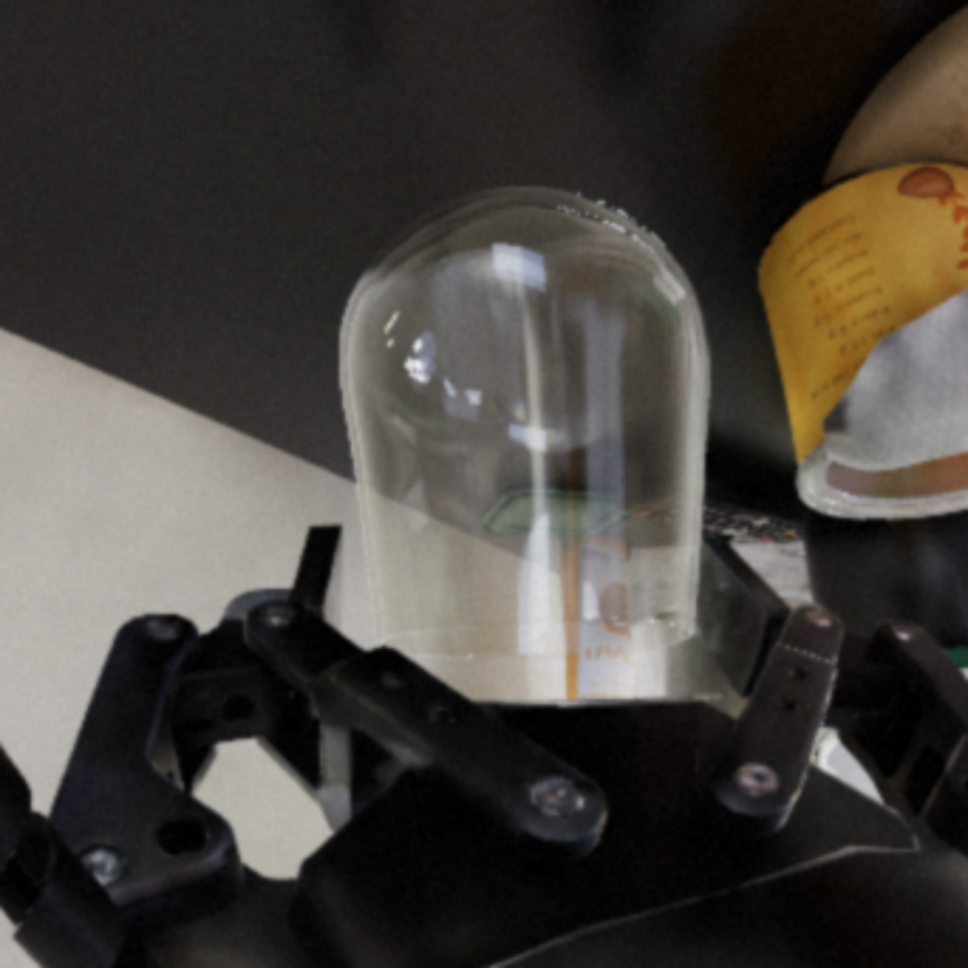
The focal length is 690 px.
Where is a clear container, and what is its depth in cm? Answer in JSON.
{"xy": [536, 442], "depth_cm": 11.9}
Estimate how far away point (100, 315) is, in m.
0.208
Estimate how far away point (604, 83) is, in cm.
12.1
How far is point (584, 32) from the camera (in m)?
0.109
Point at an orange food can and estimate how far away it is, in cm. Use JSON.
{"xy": [892, 315], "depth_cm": 11.5}
